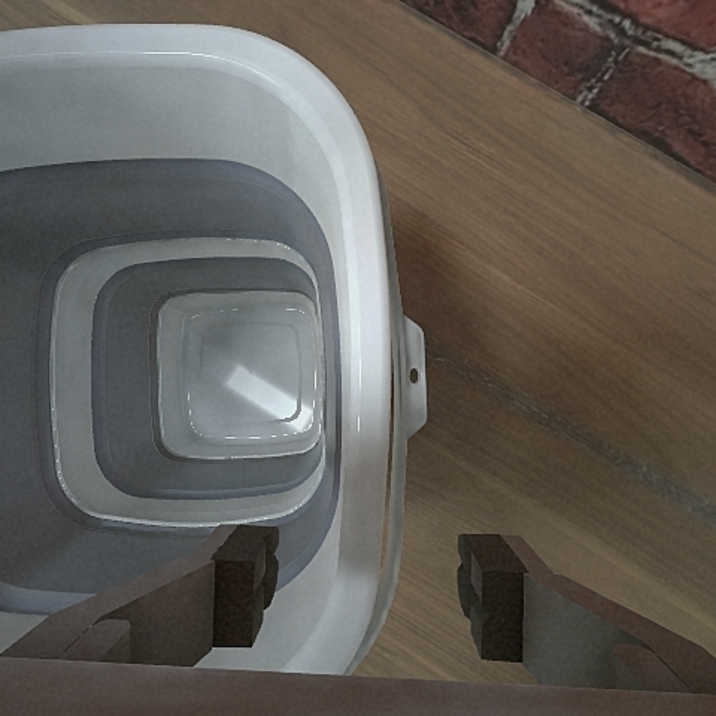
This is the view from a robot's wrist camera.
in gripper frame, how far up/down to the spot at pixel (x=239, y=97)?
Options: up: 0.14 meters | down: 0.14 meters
up: 0.14 meters
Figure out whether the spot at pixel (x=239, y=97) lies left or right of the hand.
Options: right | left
left
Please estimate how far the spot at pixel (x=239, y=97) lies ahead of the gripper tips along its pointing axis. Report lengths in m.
0.02 meters.
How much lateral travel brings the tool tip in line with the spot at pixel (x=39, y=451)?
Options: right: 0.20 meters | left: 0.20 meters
left: 0.20 meters
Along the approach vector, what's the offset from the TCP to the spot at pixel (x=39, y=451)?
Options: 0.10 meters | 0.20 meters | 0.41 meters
0.10 meters
